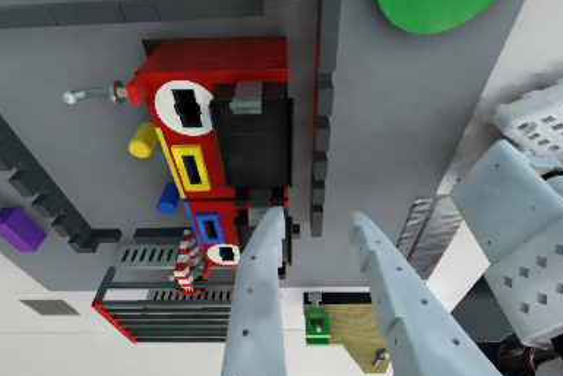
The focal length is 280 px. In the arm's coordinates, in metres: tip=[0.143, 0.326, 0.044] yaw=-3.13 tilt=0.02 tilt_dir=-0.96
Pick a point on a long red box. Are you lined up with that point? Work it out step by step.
Long red box: at (239, 145)
Where the gripper would land: (295, 102)
Error right in the image ≈ -0.028 m
Error up in the image ≈ 0.001 m
Image right, in the arm's axes = (cos(yaw), sin(yaw)) = (cos(-3.13), sin(-3.13)) = (-1.000, -0.012)
Image up, in the arm's axes = (-sin(yaw), cos(yaw)) = (0.012, -1.000)
Move = error right * image right + error up * image up = -0.028 * (-1.000, -0.012) + 0.001 * (0.012, -1.000) = (0.028, -0.001) m
Goal = tip + move = (0.143, 0.326) + (0.028, -0.001) = (0.171, 0.325) m
Distance to move = sqrt(0.028^2 + (-0.001)^2) = 0.028 m
Lined up (within 0.02 m)? 0.028 >= 0.02, so no
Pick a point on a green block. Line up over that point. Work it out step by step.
Green block: at (323, 334)
Where the gripper would land: (295, 102)
Error right in the image ≈ 0.035 m
Error up in the image ≈ -0.225 m
Image right, in the arm's axes = (cos(yaw), sin(yaw)) = (cos(-3.13), sin(-3.13)) = (-1.000, -0.012)
Image up, in the arm's axes = (-sin(yaw), cos(yaw)) = (0.012, -1.000)
Move = error right * image right + error up * image up = 0.035 * (-1.000, -0.012) + (-0.225) * (0.012, -1.000) = (-0.038, 0.225) m
Goal = tip + move = (0.143, 0.326) + (-0.038, 0.225) = (0.105, 0.551) m
Distance to move = sqrt((-0.038)^2 + 0.225^2) = 0.228 m
Lined up before moving (within 0.02 m)? 0.228 >= 0.02, so no
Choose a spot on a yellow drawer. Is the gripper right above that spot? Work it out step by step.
Yellow drawer: at (146, 141)
Where the gripper would land: (295, 102)
Error right in the image ≈ -0.081 m
Error up in the image ≈ -0.009 m
Image right, in the arm's axes = (cos(yaw), sin(yaw)) = (cos(-3.13), sin(-3.13)) = (-1.000, -0.012)
Image up, in the arm's axes = (-sin(yaw), cos(yaw)) = (0.012, -1.000)
Move = error right * image right + error up * image up = -0.081 * (-1.000, -0.012) + (-0.009) * (0.012, -1.000) = (0.081, 0.010) m
Goal = tip + move = (0.143, 0.326) + (0.081, 0.010) = (0.224, 0.336) m
Distance to move = sqrt(0.081^2 + 0.010^2) = 0.082 m
Lined up (within 0.02 m)? 0.082 >= 0.02, so no
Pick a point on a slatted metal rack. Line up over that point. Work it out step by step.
Slatted metal rack: at (149, 319)
Where the gripper would land: (295, 102)
Error right in the image ≈ -0.118 m
Error up in the image ≈ -0.176 m
Image right, in the arm's axes = (cos(yaw), sin(yaw)) = (cos(-3.13), sin(-3.13)) = (-1.000, -0.012)
Image up, in the arm's axes = (-sin(yaw), cos(yaw)) = (0.012, -1.000)
Move = error right * image right + error up * image up = -0.118 * (-1.000, -0.012) + (-0.176) * (0.012, -1.000) = (0.116, 0.177) m
Goal = tip + move = (0.143, 0.326) + (0.116, 0.177) = (0.259, 0.503) m
Distance to move = sqrt(0.116^2 + 0.177^2) = 0.212 m
Lined up before moving (within 0.02 m)? 0.212 >= 0.02, so no
